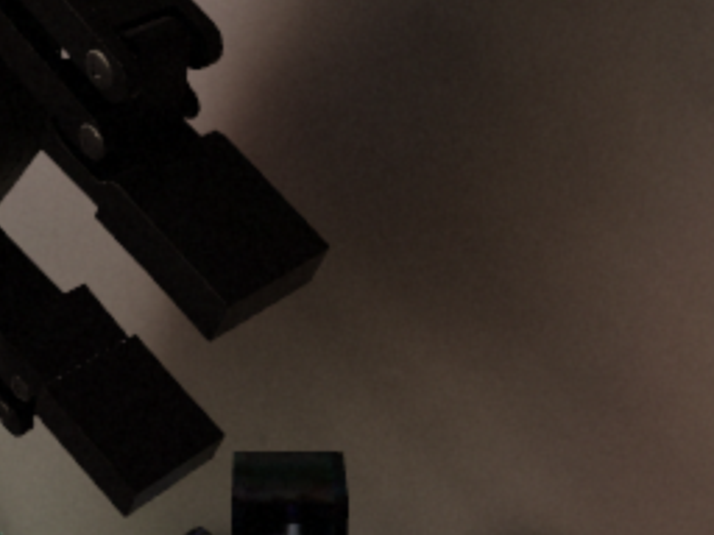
greater camera distance (the black rectangular block at (x=302, y=486), pixel (x=18, y=54)) ... pixel (x=18, y=54)
nearest to cam (pixel (x=294, y=525)|pixel (x=62, y=9)) ... pixel (x=294, y=525)
shallower of pixel (x=37, y=71) and pixel (x=59, y=332) ... pixel (x=37, y=71)
pixel (x=143, y=15) camera depth ... 0.14 meters
the black rectangular block at (x=302, y=486) distance from pixel (x=143, y=15) ... 0.06 meters
